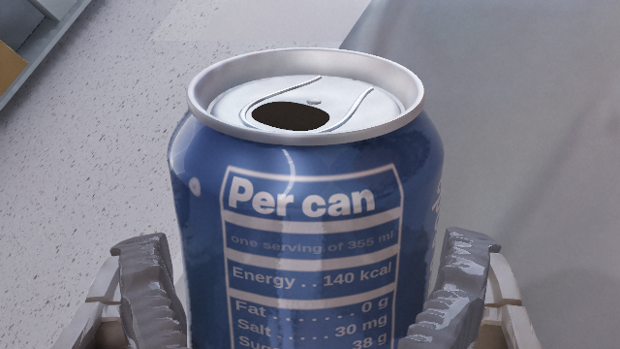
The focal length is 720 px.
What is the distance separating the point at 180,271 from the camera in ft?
6.50

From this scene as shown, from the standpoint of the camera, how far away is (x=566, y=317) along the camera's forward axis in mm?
264

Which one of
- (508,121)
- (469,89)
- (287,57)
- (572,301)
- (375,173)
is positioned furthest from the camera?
(469,89)

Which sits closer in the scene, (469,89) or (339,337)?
(339,337)

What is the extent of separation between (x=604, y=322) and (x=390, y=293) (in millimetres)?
130

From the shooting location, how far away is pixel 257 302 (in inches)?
6.13

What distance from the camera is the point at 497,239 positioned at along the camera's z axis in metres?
0.30

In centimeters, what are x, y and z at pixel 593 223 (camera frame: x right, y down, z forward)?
(11.1, 1.9, 28.0)

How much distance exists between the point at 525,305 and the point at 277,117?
0.16 meters

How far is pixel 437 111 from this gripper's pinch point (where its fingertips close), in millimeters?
188

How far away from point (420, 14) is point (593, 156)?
0.566ft

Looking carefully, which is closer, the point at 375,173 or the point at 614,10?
the point at 375,173

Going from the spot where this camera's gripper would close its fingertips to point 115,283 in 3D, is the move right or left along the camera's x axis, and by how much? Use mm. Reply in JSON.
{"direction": "left", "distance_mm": 45}

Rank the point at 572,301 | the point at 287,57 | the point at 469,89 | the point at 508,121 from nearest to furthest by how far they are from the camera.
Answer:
the point at 287,57, the point at 572,301, the point at 508,121, the point at 469,89

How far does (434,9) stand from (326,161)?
312 mm

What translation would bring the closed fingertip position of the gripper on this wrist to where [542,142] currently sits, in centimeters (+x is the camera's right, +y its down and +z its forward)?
(10.4, -3.6, 11.1)

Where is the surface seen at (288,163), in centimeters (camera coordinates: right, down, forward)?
(-0.4, -0.2, 14.4)

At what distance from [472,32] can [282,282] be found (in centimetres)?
28.2

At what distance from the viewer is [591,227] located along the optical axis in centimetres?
28.0

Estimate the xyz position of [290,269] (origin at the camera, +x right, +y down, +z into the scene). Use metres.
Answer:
(-0.004, 0.020, 0.150)

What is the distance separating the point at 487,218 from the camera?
313 mm

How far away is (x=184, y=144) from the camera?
0.16 m

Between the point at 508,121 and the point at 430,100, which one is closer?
the point at 508,121

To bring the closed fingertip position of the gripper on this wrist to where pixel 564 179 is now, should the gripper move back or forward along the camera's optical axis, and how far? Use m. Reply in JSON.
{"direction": "forward", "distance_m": 0.092}

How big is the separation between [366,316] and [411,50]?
0.935 feet

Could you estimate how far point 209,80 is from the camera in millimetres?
172

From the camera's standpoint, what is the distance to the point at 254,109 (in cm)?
16.6
